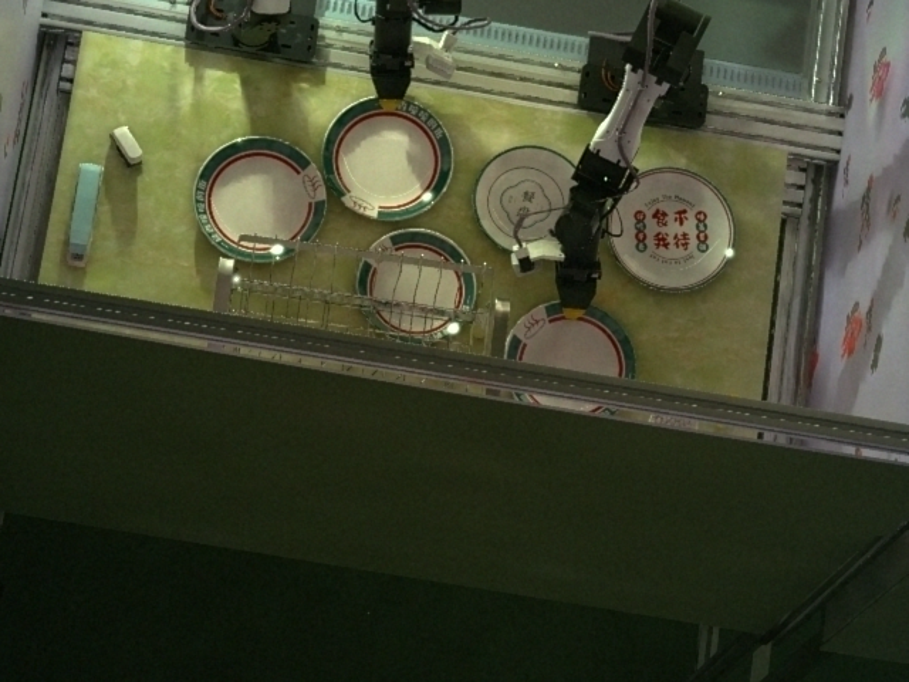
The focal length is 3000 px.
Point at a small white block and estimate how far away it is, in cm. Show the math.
Location: (118, 137)
Edges: (116, 129), (138, 165)
Span in pixels = sqrt((138 - 116)^2 + (165 - 129)^2) = 42 px
Real span: about 6.4 cm
Distance = focal length * real span / span in pixels = 3000 * 6.4 / 42 = 457.1 cm
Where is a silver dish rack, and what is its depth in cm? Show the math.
Location: (496, 318)
Edges: (217, 267), (509, 313)
Span in pixels = sqrt((509 - 217)^2 + (313 - 267)^2) = 296 px
Real span: about 40.2 cm
Distance = focal length * real span / span in pixels = 3000 * 40.2 / 296 = 407.4 cm
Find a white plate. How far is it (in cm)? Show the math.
Location: (394, 149)
Edges: (320, 157), (453, 157)
Span in pixels = 453 - 320 = 133 px
Real span: about 20.1 cm
Distance = focal length * real span / span in pixels = 3000 * 20.1 / 133 = 453.4 cm
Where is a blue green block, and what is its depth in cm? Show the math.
Location: (77, 237)
Edges: (75, 265), (91, 163)
Span in pixels = sqrt((91 - 75)^2 + (265 - 163)^2) = 103 px
Real span: about 15.3 cm
Distance = focal length * real span / span in pixels = 3000 * 15.3 / 103 = 445.6 cm
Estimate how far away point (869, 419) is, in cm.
346.7
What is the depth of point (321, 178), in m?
4.512
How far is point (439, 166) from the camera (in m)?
4.549
